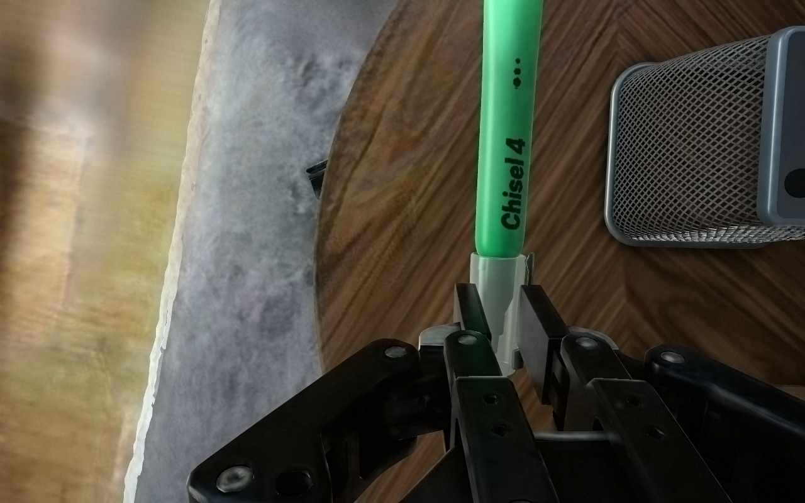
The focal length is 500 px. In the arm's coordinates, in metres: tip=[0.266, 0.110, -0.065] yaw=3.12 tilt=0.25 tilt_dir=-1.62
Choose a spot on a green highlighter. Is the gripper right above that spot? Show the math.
Green highlighter: pixel (504, 118)
Going straight down, the gripper lands at: (493, 309)
Error right in the image: about -0.001 m
Error up in the image: about 0.063 m
Image right, in the arm's axes = (cos(yaw), sin(yaw)) = (cos(3.12), sin(3.12)) = (-1.000, 0.022)
Image up, in the arm's axes = (-sin(yaw), cos(yaw)) = (-0.022, -1.000)
Move = error right * image right + error up * image up = -0.001 * (-1.000, 0.022) + 0.063 * (-0.022, -1.000) = (0.000, -0.063) m
Target = tip + move = (0.266, 0.110) + (0.000, -0.063) = (0.266, 0.047) m
Distance to move = sqrt(0.000^2 + (-0.063)^2) = 0.063 m
Lined up (within 0.02 m)? 0.063 >= 0.02, so no
